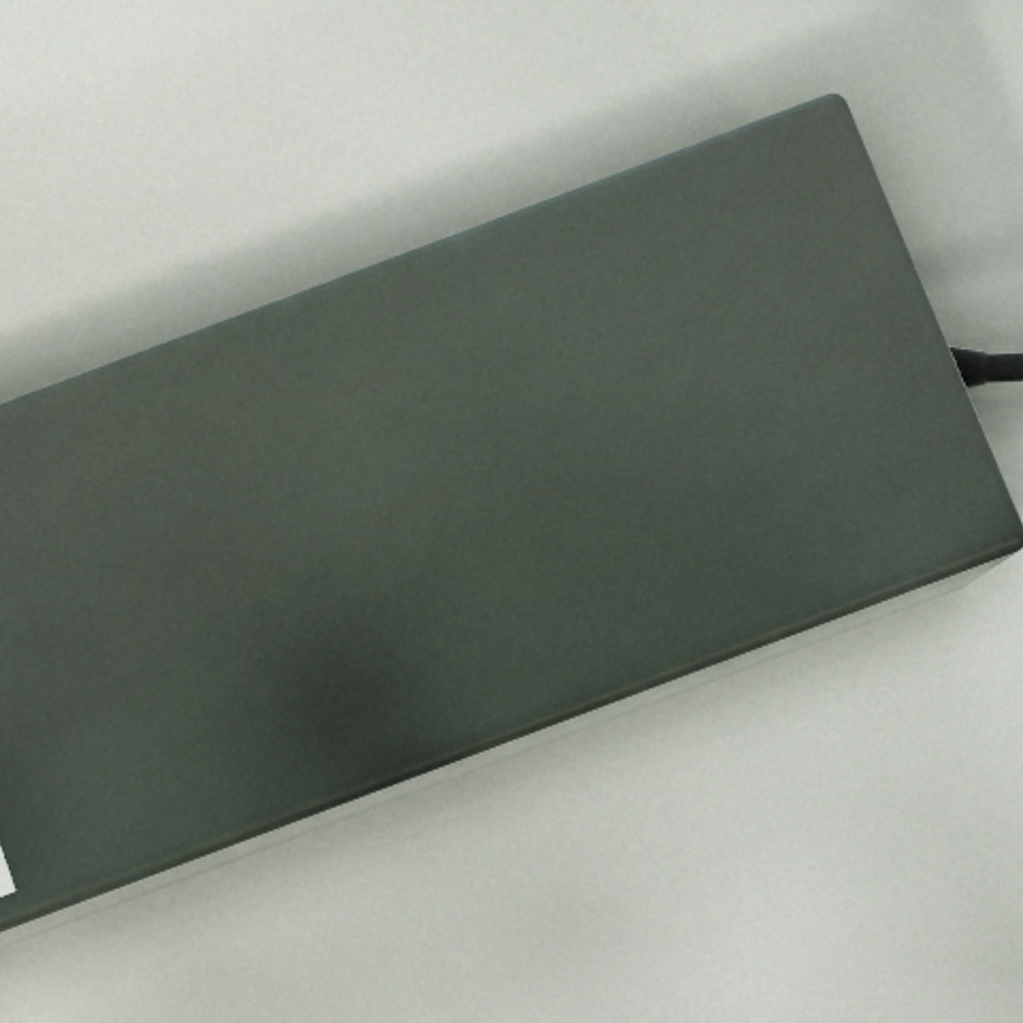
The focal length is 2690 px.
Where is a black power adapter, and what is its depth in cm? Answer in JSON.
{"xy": [275, 559], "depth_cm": 24.8}
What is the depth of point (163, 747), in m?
0.246
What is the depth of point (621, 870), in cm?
27.4
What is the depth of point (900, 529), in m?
0.246
